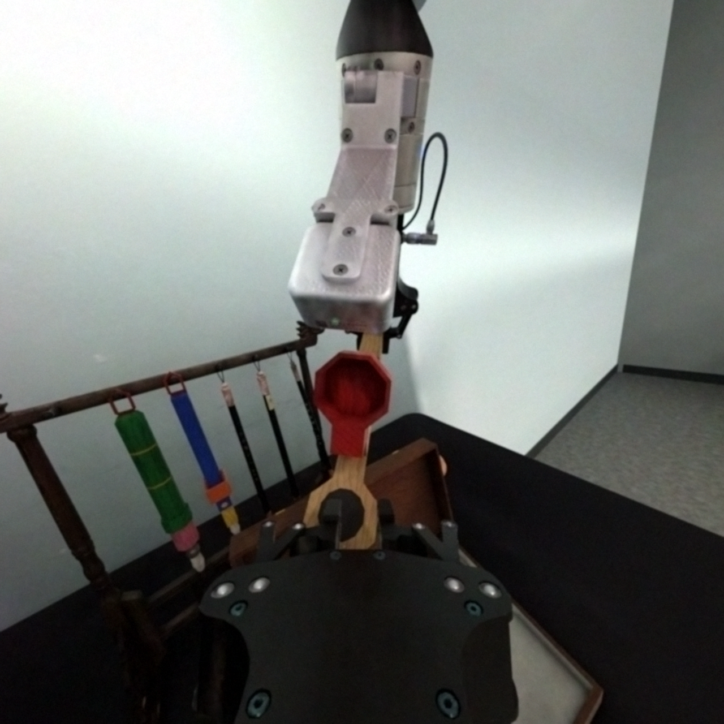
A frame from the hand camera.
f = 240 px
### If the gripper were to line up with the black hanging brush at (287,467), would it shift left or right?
left

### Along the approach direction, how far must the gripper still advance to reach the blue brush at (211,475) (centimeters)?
13.5

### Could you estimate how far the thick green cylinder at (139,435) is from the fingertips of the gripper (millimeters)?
227

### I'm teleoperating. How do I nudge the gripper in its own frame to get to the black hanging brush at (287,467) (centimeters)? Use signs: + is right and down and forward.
[-10.0, 3.2, 19.1]

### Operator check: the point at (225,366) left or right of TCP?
left

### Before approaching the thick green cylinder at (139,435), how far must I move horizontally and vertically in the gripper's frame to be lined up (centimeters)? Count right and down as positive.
[-20.8, -2.9]

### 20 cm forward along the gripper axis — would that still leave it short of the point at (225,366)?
no

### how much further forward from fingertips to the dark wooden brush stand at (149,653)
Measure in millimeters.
154

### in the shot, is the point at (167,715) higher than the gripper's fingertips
no

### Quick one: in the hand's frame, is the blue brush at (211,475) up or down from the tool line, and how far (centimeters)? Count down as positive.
2.3

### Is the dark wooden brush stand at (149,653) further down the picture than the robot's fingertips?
yes

